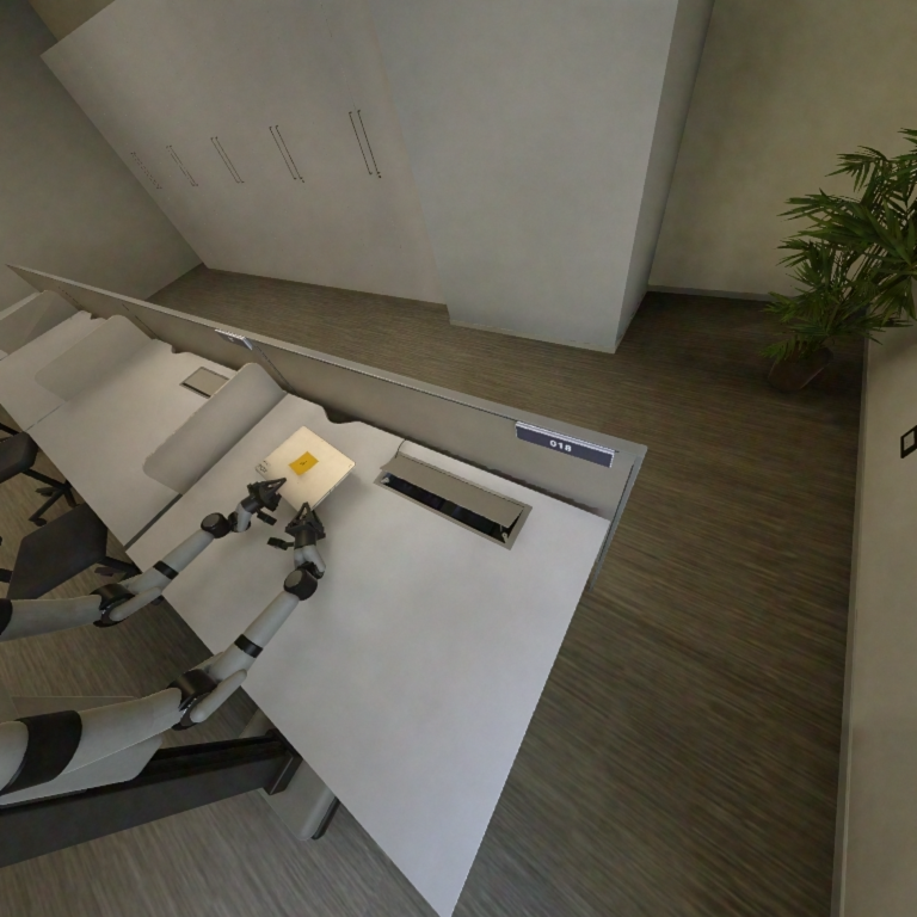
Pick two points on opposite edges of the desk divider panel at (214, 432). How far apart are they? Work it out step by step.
Physical span ≈ 18.9 cm
Edge pixels: (195, 412), (230, 449)
Span in the image = √((230 - 195)² + (449 - 412)²) = 51 px
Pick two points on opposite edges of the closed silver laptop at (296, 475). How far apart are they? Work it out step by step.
Physical span ≈ 21.8 cm
Edge pixels: (279, 493), (329, 443)
Span in the image = √((329 - 279)² + (493 - 443)²) = 71 px
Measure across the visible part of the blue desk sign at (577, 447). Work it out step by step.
Physical span ≈ 21.9 cm
Edge pixels: (515, 428), (612, 459)
Span in the image = √((612 - 515)² + (459 - 428)²) = 102 px
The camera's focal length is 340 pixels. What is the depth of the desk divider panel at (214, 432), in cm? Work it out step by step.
Distance from the camera = focal length × physical span / span in the image = 340 × 18.9 / 51 = 126.0 cm
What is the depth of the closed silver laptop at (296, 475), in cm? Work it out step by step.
Distance from the camera = focal length × physical span / span in the image = 340 × 21.8 / 71 = 104.4 cm
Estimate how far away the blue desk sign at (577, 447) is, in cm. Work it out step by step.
Distance from the camera = focal length × physical span / span in the image = 340 × 21.9 / 102 = 73.0 cm
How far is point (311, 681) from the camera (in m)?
0.822
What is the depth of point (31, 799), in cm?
61.6
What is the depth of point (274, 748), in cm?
123.4
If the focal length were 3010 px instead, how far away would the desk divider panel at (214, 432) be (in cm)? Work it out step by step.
Distance from the camera = focal length × physical span / span in the image = 3010 × 18.9 / 51 = 1115.5 cm
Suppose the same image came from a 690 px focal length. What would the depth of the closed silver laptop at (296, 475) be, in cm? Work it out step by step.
Distance from the camera = focal length × physical span / span in the image = 690 × 21.8 / 71 = 211.9 cm
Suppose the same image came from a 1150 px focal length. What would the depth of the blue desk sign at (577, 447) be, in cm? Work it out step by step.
Distance from the camera = focal length × physical span / span in the image = 1150 × 21.9 / 102 = 246.9 cm
